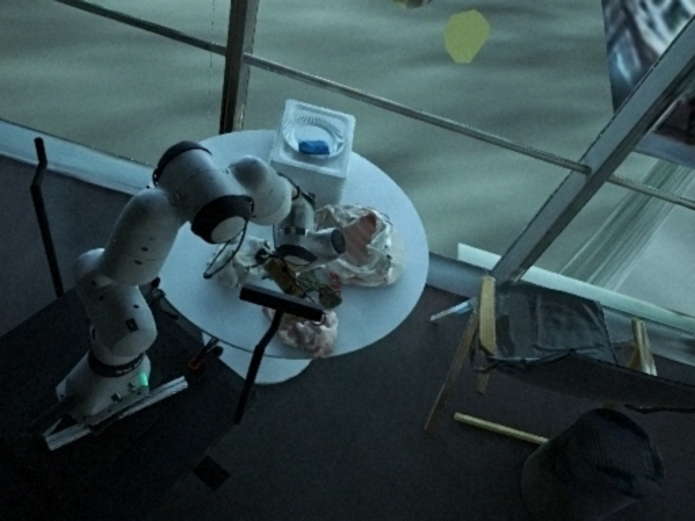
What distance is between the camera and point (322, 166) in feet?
6.290

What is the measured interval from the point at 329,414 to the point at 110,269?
149.8cm

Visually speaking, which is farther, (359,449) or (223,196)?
(359,449)

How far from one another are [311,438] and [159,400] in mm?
967

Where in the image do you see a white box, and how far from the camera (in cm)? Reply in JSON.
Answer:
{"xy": [330, 186], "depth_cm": 192.5}

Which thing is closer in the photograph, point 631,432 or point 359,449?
point 631,432

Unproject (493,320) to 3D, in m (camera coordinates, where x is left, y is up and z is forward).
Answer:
(-0.561, -0.232, 2.132)

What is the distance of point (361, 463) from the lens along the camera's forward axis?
89.04 inches

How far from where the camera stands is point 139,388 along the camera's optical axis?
139.4 cm

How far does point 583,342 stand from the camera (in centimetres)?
242.8

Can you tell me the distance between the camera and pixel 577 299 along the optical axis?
8.406ft

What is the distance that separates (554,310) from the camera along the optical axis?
249.2cm

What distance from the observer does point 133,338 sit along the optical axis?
1.093m

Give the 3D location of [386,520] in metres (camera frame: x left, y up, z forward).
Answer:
(-0.150, -1.010, 2.153)

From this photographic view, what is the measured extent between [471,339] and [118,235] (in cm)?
164.3

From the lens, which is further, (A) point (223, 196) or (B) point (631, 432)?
(B) point (631, 432)

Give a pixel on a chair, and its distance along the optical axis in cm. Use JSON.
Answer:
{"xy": [508, 339], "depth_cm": 234.9}

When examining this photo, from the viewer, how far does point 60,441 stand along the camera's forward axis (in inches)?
51.17

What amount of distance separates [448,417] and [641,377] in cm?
101.1

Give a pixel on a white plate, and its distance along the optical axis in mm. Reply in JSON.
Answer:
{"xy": [330, 133], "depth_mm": 2026}

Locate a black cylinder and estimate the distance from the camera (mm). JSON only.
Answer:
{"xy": [553, 476], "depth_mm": 2148}
